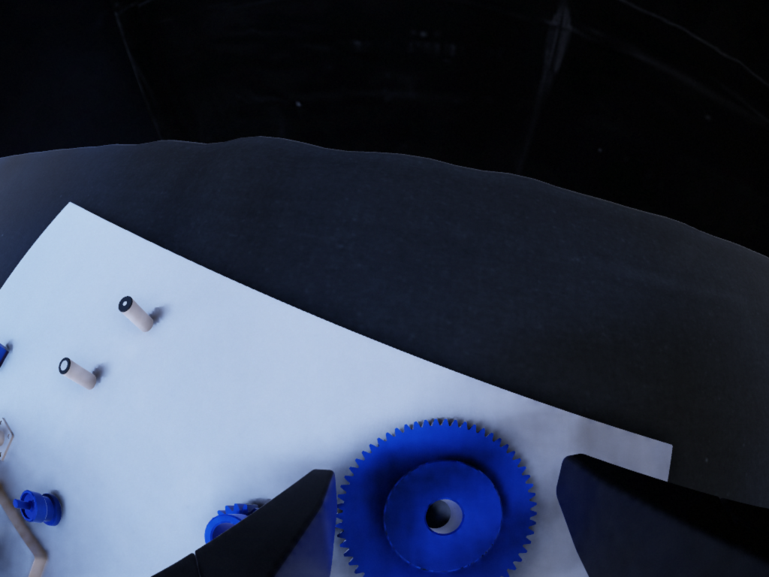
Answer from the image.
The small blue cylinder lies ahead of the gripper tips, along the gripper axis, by 13 mm.
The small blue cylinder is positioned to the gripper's left.
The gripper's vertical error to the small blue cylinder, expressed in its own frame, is 48 mm down.
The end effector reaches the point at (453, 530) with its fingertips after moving 5 mm right, 27 mm down and 16 mm forward.
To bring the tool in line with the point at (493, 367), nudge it right.
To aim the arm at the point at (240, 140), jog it 107 mm left and 123 mm up.
